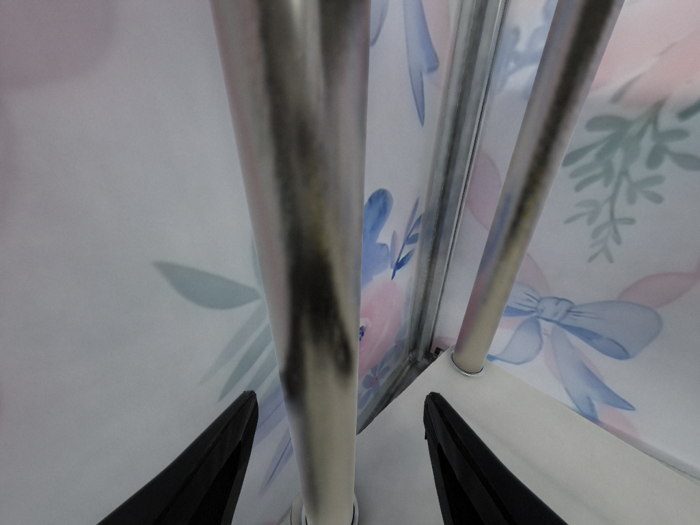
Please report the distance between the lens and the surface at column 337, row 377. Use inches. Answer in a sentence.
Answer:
In this image, the depth of the surface at column 337, row 377 is roughly 2.6 inches.
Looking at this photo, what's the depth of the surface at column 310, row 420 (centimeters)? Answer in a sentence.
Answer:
Looking through the camera, the surface at column 310, row 420 is about 7.2 centimeters away.
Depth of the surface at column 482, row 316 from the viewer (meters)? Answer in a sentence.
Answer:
Measured from the camera, the surface at column 482, row 316 is 0.186 meters away.
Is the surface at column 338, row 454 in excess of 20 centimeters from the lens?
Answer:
Nope.
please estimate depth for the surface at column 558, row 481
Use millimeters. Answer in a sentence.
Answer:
The distance between the lens and the surface at column 558, row 481 is 147 millimeters.
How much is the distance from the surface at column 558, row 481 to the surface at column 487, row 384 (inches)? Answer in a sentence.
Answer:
In the real scene, the surface at column 558, row 481 and the surface at column 487, row 384 are separated by 2.6 inches, point to point.
